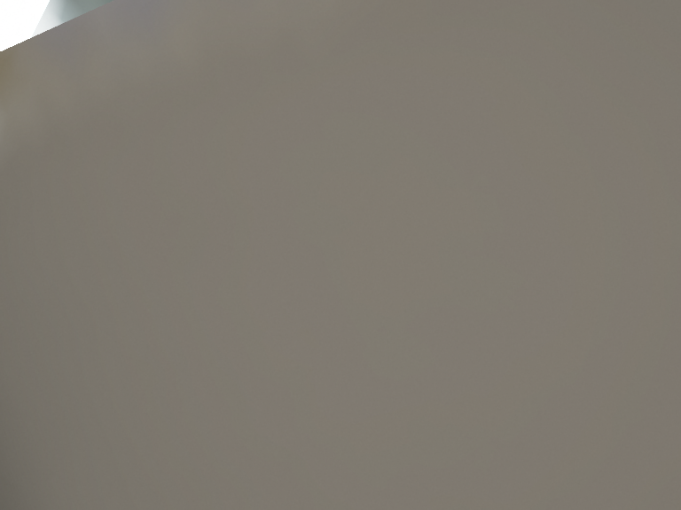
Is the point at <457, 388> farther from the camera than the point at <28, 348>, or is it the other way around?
the point at <28, 348>
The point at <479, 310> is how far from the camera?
2.35 metres
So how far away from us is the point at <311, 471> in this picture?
2.76 metres
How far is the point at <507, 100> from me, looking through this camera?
2.13 metres
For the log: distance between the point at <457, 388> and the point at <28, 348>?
2.01 metres
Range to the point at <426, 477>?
2.60 metres
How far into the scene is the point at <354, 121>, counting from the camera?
2.31 metres
